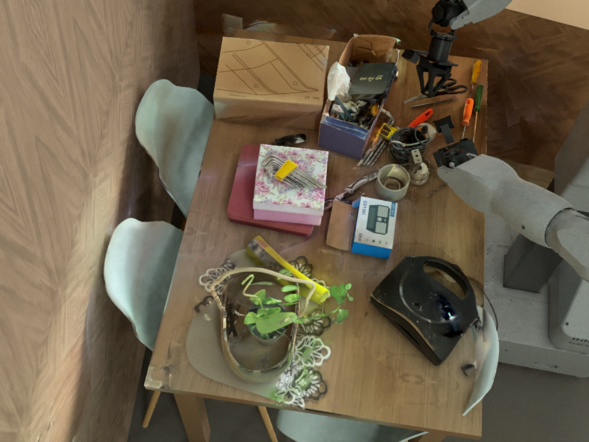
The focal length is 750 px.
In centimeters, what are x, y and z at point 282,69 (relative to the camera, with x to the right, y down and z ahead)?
(-3.3, -41.9, 208.9)

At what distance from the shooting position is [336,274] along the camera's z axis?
1936mm

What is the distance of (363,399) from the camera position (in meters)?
1.777

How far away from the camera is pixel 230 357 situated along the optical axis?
5.677 ft

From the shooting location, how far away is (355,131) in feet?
6.656

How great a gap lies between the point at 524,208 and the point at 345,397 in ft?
2.015

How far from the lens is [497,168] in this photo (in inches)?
64.37

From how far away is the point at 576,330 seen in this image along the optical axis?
230.5 centimetres

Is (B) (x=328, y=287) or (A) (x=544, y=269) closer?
(B) (x=328, y=287)

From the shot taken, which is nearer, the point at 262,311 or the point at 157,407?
the point at 262,311

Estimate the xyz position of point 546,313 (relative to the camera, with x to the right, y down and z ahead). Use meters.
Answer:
(0.820, 0.303, 2.452)

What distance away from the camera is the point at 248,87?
6.790 feet

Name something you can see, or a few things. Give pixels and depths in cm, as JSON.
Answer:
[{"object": "white lamp carton", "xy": [379, 216], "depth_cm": 195.7}, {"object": "open cardboard box", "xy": [352, 142], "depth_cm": 205.8}, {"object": "black sandwich maker", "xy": [415, 309], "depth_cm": 180.6}, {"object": "potted green plant", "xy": [265, 315], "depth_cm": 165.2}, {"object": "black scissors", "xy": [447, 91], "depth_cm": 206.2}, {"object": "black media box", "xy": [379, 83], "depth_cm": 209.9}]

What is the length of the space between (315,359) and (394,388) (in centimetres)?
19.9

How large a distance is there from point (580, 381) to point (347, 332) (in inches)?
46.08

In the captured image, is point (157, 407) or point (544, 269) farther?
point (157, 407)

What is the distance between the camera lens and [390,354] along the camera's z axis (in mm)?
1835

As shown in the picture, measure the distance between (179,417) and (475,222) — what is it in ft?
3.850
